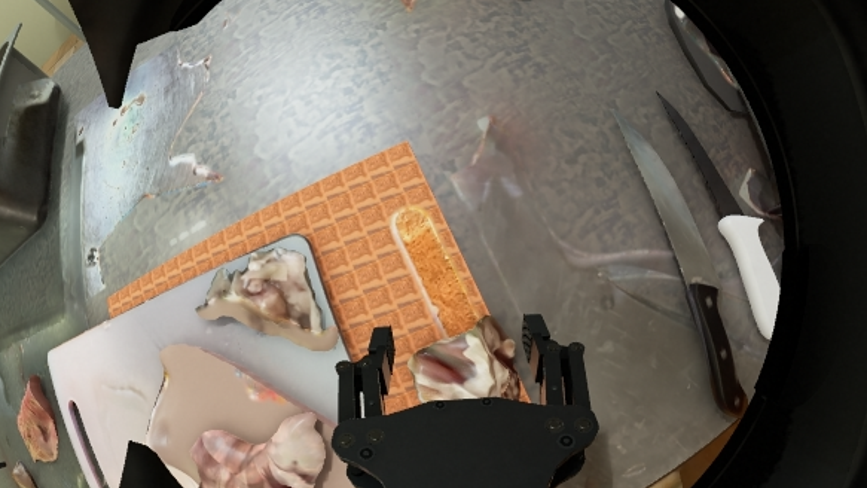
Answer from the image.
Would a 8 centimetres advance of the TCP along its approach vector fall short of the dark handled steel knife at (664,188)? Answer in JSON.
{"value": true}
Would a 22 centimetres advance of the TCP along its approach vector fall short of the white handled knife at (732,220)? Answer in JSON.
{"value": false}
Would a 16 centimetres advance of the TCP along its approach vector fall short of the spot at pixel (213,112)? Answer in JSON.
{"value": true}
Would a 1.8 centimetres advance of the TCP along its approach vector fall short of the spot at pixel (232,368)? Answer in JSON.
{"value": true}
